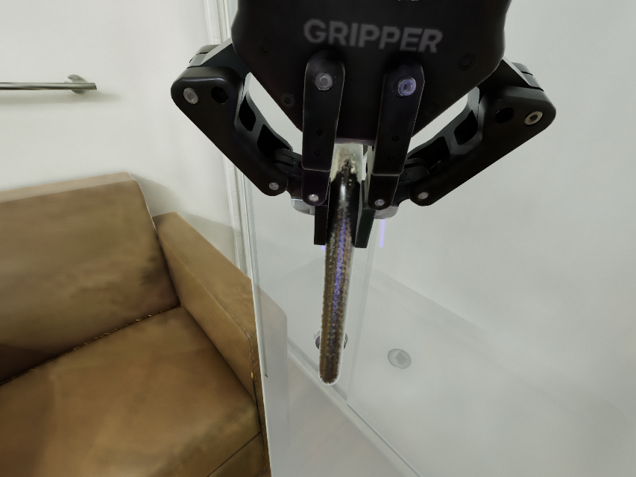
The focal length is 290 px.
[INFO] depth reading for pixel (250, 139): 11.8 cm
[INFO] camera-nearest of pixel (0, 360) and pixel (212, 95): pixel (212, 95)
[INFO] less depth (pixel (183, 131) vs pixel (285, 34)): pixel (285, 34)
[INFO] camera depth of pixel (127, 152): 97.4 cm
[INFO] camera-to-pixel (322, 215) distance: 15.1 cm
